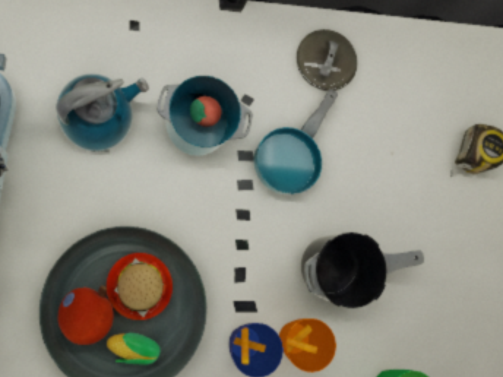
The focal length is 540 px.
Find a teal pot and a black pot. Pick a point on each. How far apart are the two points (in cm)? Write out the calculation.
Teal pot: pixel (201, 143), depth ≈ 90.9 cm
Black pot: pixel (344, 278), depth ≈ 91.2 cm
Offset in the image plane ≈ 32.9 cm
Depth offset = 91.2 - 90.9 = 0.3 cm
Straight-line distance = sqrt(offset in the image plane^2 + depth offset^2) = sqrt(32.9^2 + 0.3^2) = 32.9 cm
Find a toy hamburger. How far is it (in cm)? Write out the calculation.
Location: (132, 292)
Opposite edges: (121, 304), (158, 267)
Size in the image = sqrt((158 - 121)^2 + (304 - 267)^2) = 52 px
True size ≈ 7.7 cm
Depth = focal length * true size / size in the image = 540 * 7.7 / 52 = 80.0 cm
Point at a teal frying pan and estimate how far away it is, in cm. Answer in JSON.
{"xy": [278, 165], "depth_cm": 92.3}
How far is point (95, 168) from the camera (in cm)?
88.0
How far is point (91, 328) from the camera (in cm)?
77.0
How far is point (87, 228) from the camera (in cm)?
86.4
